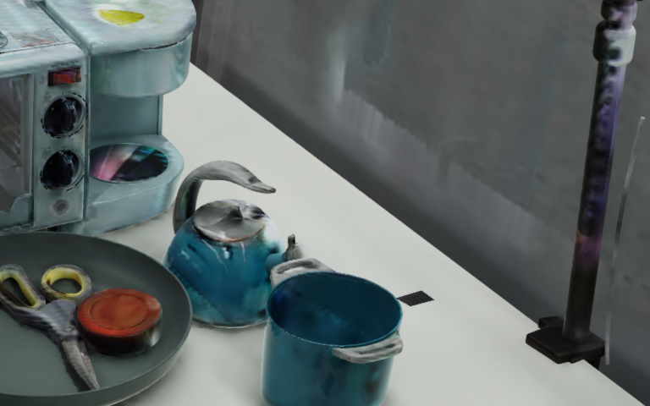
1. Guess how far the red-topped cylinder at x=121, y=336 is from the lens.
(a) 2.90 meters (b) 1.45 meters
(b) 1.45 meters
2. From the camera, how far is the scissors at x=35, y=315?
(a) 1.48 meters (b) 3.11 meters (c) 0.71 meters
(a) 1.48 meters
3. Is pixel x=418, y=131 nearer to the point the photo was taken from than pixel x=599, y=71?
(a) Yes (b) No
(b) No
